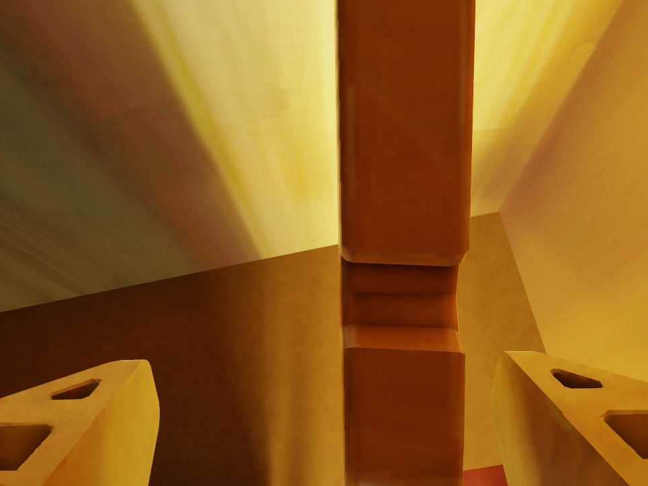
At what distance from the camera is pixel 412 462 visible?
71 millimetres

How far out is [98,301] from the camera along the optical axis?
1196mm

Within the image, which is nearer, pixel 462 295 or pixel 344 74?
pixel 344 74

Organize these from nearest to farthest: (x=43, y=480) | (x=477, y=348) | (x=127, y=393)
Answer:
(x=43, y=480)
(x=127, y=393)
(x=477, y=348)

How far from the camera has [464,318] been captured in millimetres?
1146

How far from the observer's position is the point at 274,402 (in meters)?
1.113

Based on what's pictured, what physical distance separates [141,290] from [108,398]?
117.4 centimetres

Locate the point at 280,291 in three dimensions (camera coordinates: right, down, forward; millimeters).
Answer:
(-86, 97, 1183)

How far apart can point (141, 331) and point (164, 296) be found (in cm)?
8.1

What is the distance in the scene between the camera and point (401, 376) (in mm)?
69

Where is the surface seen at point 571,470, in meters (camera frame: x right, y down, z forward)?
(0.029, 0.027, 0.070)

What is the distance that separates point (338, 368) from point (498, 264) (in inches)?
14.83

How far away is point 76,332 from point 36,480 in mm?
1220

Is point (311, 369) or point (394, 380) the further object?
point (311, 369)

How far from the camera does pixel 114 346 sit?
1.164 meters

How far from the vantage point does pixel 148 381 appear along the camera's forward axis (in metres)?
0.093

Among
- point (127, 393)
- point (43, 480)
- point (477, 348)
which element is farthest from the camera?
point (477, 348)

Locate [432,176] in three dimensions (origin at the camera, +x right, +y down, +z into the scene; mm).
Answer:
(12, -7, 63)

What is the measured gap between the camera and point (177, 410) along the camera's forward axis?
1.118 meters

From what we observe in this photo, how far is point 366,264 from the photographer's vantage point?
0.071m

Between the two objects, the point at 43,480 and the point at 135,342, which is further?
the point at 135,342

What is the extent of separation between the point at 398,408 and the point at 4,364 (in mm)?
1287
